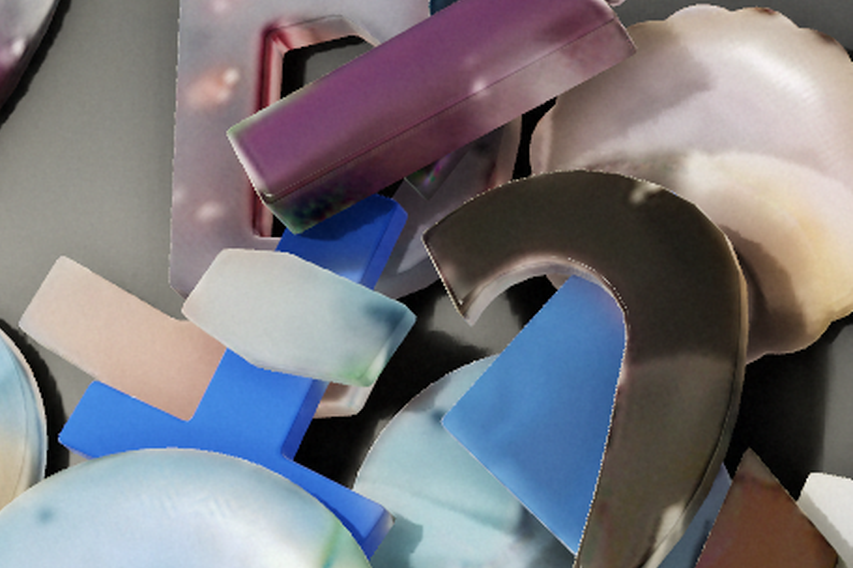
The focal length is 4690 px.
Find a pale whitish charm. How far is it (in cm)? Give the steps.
Position in the image: (298, 326)
Opposite edges: (202, 278), (388, 361)
Size in the image = √((388 - 202)² + (361 - 278)²) = 204 px
Real size ≈ 2.5 cm
Depth = focal length · real size / size in the image = 4690 · 2.5 / 204 = 57.5 cm
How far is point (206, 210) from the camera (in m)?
0.587
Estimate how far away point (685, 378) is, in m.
0.551
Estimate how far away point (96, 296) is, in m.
0.588
